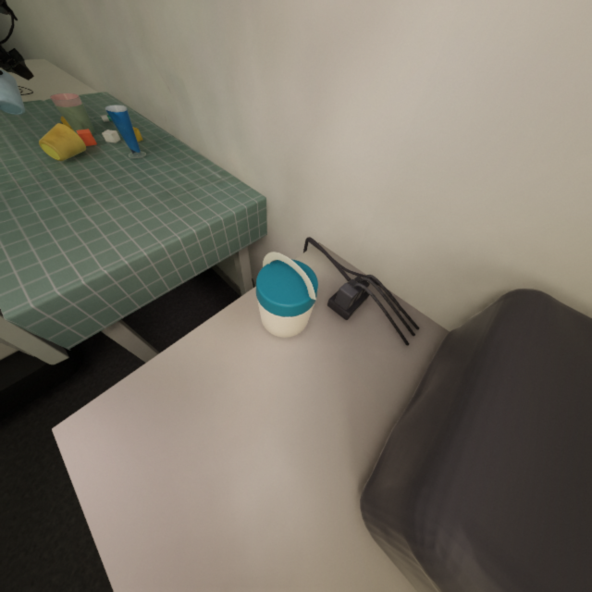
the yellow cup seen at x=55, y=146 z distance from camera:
62.6 cm.
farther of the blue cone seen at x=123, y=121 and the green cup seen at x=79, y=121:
The green cup.
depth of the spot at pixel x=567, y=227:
26.0 cm.
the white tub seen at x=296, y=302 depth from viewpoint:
32.9 cm.
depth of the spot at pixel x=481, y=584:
13.3 cm.
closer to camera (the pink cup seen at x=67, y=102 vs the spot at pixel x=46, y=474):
The pink cup seen at x=67, y=102.
